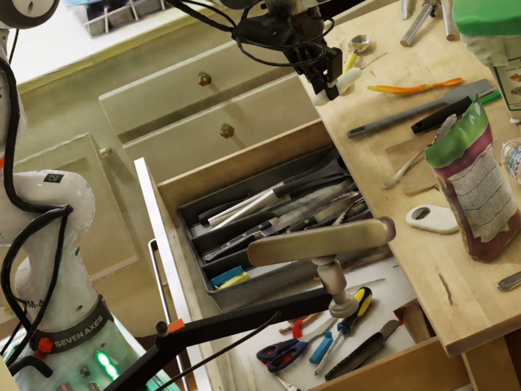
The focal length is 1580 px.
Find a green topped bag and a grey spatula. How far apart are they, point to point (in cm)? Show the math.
Green topped bag: pixel (493, 217), depth ≈ 224.7 cm
Grey spatula: pixel (473, 89), depth ≈ 268.0 cm
Gap in the image plane ≈ 21.1 cm
Depth gap = 268.0 − 224.7 = 43.3 cm
Total distance = √(gap in the image plane² + depth gap²) = √(21.1² + 43.3²) = 48.2 cm
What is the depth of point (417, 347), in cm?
231.2
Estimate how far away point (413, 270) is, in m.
2.311
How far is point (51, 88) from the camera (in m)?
3.364
